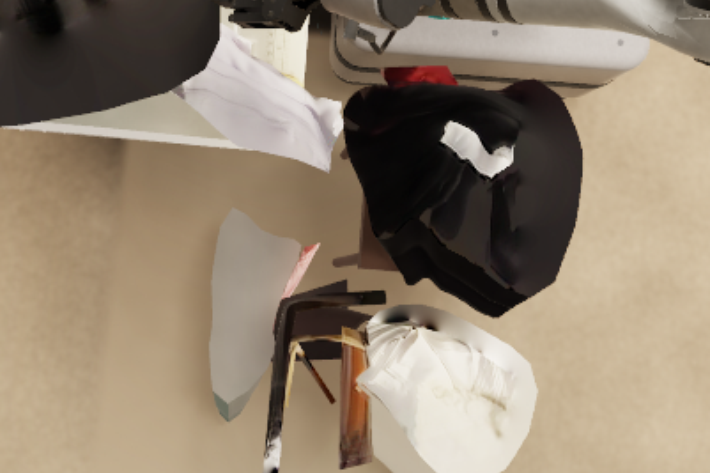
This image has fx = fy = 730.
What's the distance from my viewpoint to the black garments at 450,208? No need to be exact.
about 0.94 meters
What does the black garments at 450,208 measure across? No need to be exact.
about 0.29 meters
